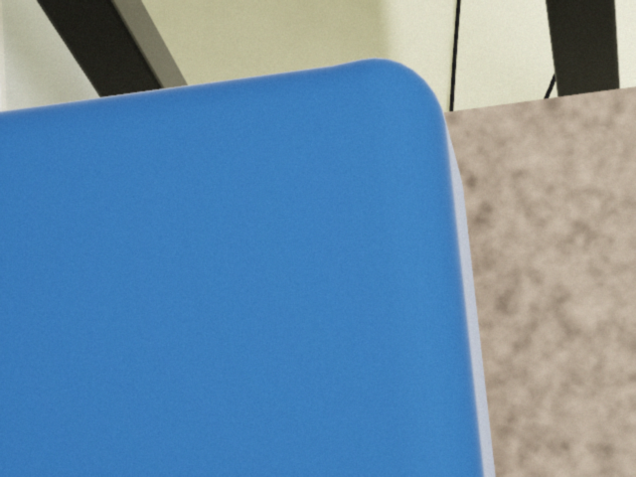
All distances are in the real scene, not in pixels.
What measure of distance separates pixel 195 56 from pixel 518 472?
979 millimetres

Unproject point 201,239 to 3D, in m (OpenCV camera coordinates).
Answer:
(-0.053, 0.001, 1.000)

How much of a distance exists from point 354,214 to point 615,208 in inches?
7.90

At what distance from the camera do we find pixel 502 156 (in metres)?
1.158

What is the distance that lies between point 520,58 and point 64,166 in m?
0.997

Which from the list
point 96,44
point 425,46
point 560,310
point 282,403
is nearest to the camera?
point 282,403

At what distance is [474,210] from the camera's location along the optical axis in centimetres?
115.1

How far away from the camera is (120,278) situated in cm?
100.0

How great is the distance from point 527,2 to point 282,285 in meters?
1.043

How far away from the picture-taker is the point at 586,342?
1120mm

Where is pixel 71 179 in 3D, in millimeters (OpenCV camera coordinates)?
(-115, -28, 1022)

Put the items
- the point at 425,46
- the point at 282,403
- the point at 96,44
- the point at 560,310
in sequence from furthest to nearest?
1. the point at 425,46
2. the point at 96,44
3. the point at 560,310
4. the point at 282,403

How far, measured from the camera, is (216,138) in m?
1.018

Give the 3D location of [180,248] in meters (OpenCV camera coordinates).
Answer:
(-0.063, 0.005, 1.000)

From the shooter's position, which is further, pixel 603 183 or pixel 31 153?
pixel 603 183

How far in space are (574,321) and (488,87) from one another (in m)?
0.857

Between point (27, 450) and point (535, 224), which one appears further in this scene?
point (535, 224)

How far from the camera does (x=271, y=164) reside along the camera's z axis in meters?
1.008

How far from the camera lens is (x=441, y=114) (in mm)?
1028

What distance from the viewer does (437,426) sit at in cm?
95.9

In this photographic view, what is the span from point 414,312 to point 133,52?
660 mm

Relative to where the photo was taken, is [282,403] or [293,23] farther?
[293,23]

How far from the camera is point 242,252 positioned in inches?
39.19
